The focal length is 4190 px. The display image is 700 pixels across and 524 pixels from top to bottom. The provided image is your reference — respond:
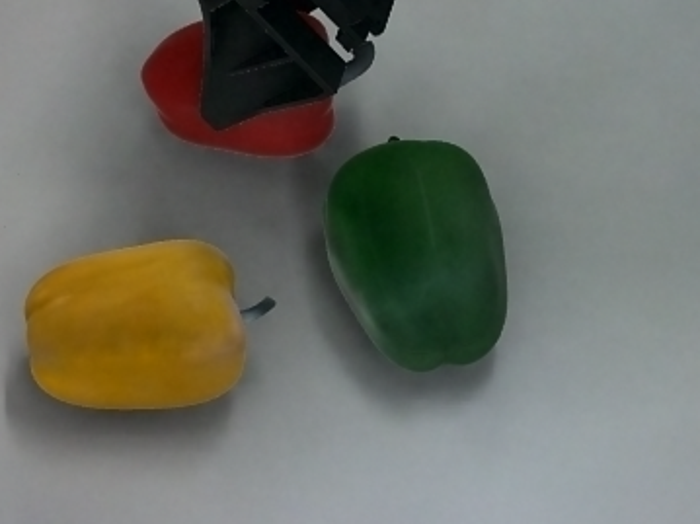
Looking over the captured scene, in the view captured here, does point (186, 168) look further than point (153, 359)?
Yes

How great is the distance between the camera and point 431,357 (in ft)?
5.786

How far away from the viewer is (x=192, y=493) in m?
1.744

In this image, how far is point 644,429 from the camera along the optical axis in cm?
177.8

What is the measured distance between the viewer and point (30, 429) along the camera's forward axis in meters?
1.758

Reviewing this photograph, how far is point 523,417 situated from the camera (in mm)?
1778

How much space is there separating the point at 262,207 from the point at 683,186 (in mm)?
188

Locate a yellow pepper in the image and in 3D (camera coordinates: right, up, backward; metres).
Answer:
[121, 326], at (-0.093, -0.026, -1.721)

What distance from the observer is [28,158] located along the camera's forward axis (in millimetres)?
1842

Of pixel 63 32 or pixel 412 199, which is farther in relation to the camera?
pixel 63 32

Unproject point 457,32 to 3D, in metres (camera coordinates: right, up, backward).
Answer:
(0.049, 0.104, -1.901)

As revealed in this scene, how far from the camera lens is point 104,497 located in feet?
5.710

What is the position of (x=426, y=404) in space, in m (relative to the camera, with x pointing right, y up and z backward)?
(0.032, -0.060, -1.779)

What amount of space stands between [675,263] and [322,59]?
192mm

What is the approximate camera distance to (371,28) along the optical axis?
1.759 metres

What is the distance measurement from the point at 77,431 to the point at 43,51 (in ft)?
0.672

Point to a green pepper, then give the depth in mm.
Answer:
[443,302], 1752 mm

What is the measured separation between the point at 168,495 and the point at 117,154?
18.0 cm
